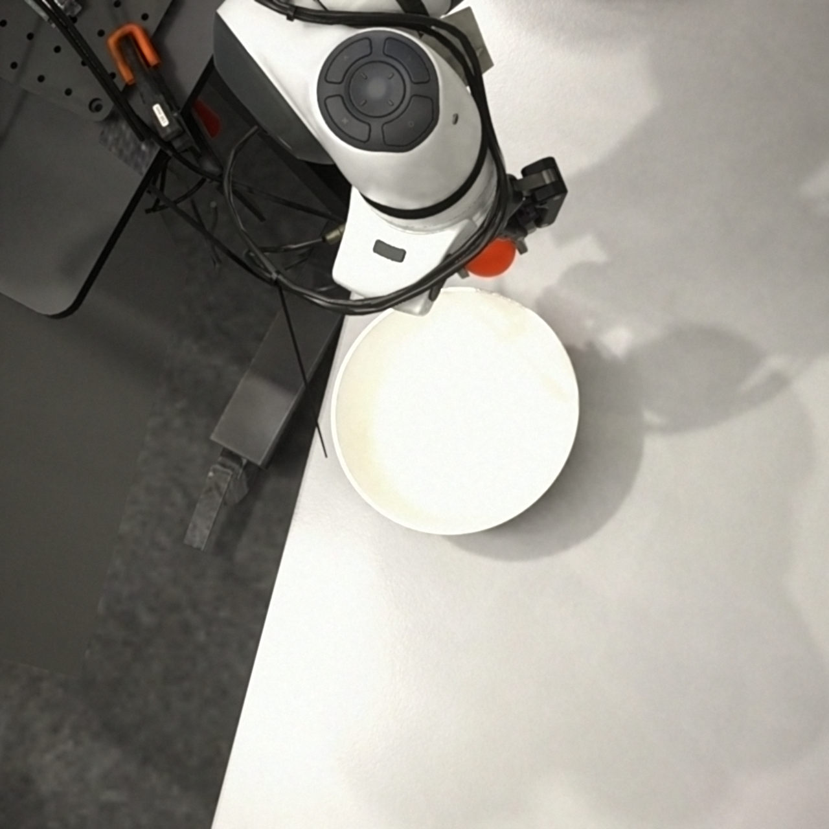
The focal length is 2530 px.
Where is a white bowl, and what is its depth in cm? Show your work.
Pixel: (445, 381)
Edge pixels: (338, 456), (573, 368)
Size in pixels = sqrt((573 - 338)**2 + (456 - 368)**2) = 251 px
Actual size ~ 17.7 cm
Depth = focal length * actual size / size in pixels = 2530 * 17.7 / 251 = 178.4 cm
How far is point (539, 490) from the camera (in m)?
1.770
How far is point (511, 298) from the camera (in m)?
1.771
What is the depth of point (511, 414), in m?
1.824
